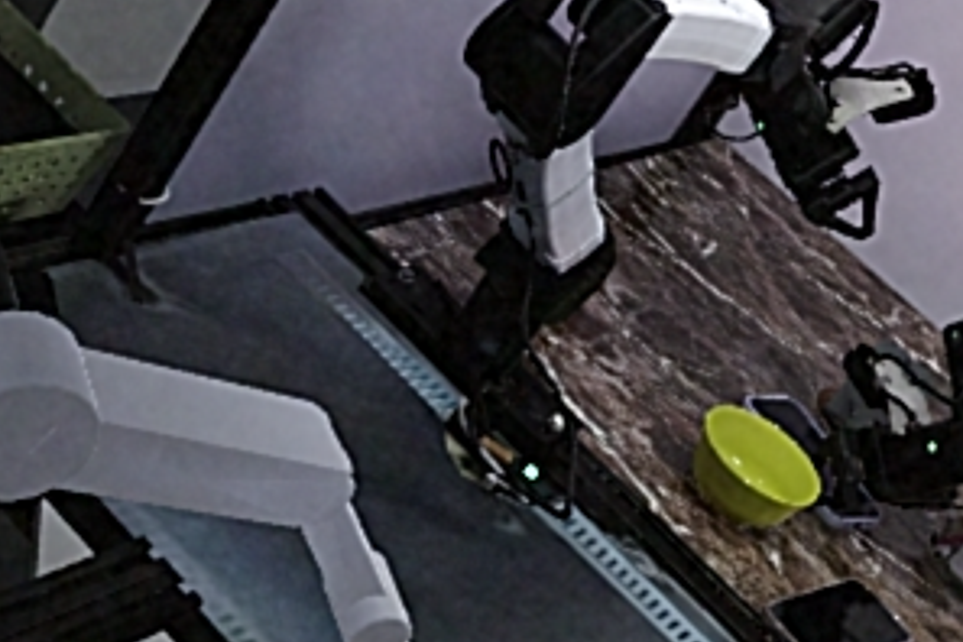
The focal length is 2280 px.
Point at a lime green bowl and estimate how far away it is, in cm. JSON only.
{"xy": [757, 465], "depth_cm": 194.6}
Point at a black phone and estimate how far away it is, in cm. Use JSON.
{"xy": [867, 630], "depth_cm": 183.9}
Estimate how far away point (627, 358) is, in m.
2.02
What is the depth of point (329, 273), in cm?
184.1
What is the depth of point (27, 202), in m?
1.65
